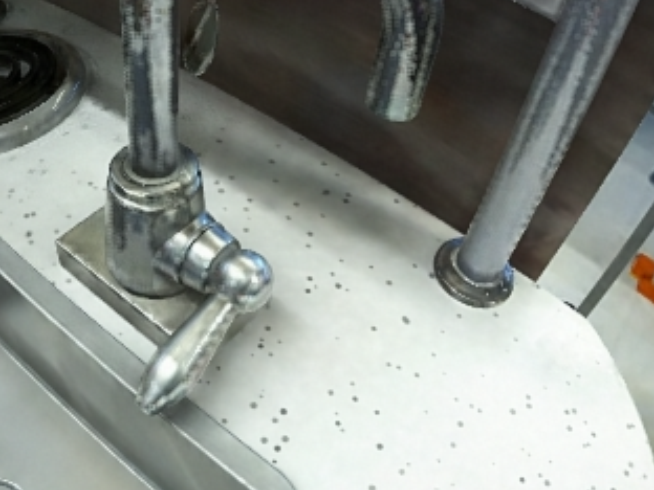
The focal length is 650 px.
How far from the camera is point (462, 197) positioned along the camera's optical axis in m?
0.341

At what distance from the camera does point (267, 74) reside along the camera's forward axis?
0.376m

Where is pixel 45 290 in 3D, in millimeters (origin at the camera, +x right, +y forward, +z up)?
(-131, 284, -19)

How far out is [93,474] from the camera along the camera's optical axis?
29.5 cm

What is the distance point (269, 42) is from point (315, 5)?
0.044 metres

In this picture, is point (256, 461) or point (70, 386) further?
point (70, 386)

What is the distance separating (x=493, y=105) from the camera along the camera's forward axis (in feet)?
0.979

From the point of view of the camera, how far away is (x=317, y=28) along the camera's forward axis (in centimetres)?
33.4

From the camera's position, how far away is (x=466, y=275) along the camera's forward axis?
323mm

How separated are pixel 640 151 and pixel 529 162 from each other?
1421mm

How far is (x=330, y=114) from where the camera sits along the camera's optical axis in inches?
14.36

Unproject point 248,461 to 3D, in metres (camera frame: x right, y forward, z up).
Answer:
(-0.031, 0.247, -0.086)

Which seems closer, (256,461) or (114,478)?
(256,461)

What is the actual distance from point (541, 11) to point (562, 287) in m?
0.972

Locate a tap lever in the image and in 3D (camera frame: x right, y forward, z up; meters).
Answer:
(185, 367), at (-0.052, 0.233, -0.045)

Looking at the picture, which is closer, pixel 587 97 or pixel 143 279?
pixel 587 97

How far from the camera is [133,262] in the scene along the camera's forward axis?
10.00 inches

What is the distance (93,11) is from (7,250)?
0.225m
